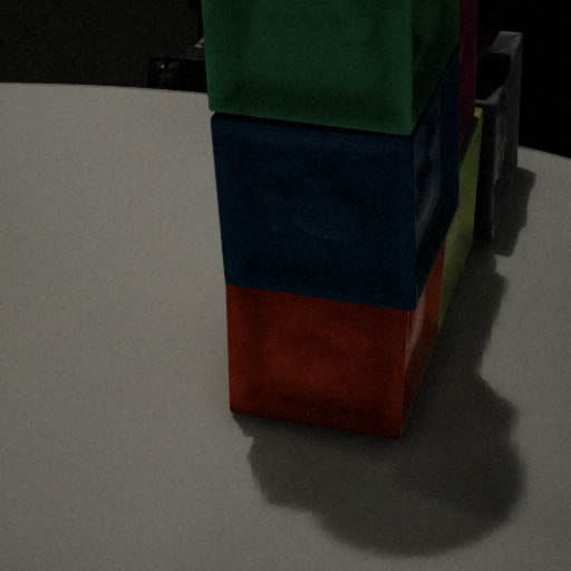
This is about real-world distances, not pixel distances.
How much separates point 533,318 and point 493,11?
100 mm

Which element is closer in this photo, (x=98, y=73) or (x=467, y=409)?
(x=467, y=409)

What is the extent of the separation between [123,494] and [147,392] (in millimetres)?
46

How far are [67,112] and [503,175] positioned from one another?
0.179 metres

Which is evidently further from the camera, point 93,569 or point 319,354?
point 319,354

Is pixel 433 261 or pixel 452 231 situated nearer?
pixel 433 261

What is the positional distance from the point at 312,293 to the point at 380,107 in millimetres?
61

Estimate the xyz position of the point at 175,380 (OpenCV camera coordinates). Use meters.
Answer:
(-0.034, 0.030, 0.502)

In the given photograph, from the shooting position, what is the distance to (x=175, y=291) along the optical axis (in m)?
0.541

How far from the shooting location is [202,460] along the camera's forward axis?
47.1 cm

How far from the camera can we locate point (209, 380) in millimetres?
502

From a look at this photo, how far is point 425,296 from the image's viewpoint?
49.8 centimetres

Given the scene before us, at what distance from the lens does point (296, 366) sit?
0.472 metres

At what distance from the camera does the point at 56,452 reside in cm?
47.7

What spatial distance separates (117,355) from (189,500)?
0.073 m

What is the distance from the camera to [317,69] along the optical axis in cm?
40.7

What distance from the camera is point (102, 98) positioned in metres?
0.654

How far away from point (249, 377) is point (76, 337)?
72 millimetres

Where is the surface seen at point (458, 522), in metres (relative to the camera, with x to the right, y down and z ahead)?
(0.048, 0.065, 0.446)

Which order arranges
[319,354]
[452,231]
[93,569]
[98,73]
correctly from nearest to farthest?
[93,569] → [319,354] → [452,231] → [98,73]

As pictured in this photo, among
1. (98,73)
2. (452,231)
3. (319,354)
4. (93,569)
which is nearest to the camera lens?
(93,569)

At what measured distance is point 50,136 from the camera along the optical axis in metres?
0.630

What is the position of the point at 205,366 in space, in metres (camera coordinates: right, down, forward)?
(-0.025, 0.025, 0.508)
